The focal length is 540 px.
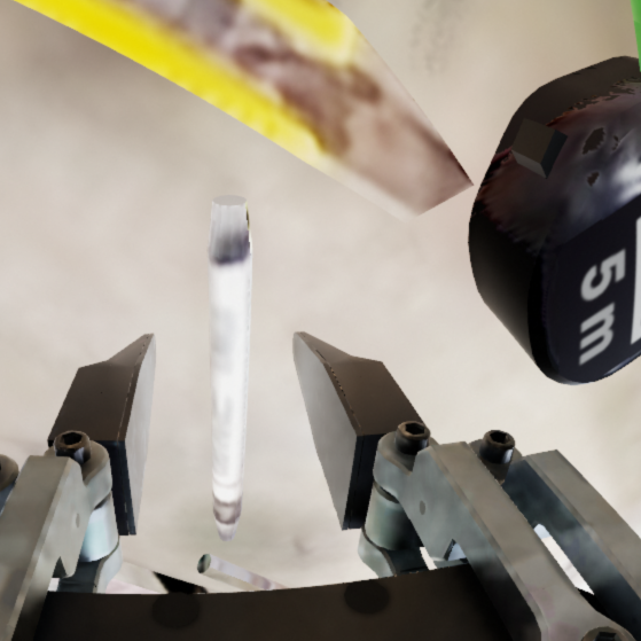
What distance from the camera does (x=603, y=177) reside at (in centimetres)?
10.2

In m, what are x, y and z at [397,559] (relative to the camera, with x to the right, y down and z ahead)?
(0.013, 0.037, 0.078)

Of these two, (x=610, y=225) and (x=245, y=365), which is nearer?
(x=610, y=225)

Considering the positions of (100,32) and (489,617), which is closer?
(489,617)

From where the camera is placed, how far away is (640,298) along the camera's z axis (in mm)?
122

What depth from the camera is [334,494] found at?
9.7 centimetres

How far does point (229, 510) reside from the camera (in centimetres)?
16.9

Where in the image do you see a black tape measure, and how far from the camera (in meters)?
[584, 174], 0.103 meters

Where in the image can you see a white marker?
[227, 330]

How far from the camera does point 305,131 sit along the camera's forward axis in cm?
11.0

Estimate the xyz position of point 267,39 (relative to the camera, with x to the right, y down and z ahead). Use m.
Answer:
(-0.008, -0.057, 0.099)

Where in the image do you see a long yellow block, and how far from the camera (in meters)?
[225,15], 0.094 meters

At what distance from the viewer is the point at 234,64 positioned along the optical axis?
0.100m

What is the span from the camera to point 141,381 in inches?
3.94

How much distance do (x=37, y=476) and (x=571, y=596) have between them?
58mm

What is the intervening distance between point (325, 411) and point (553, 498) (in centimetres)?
5.4

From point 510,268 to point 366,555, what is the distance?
74 millimetres

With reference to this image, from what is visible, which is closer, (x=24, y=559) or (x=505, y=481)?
(x=24, y=559)

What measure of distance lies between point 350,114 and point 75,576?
10.2 cm

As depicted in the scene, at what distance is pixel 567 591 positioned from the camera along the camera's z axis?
0.145 feet
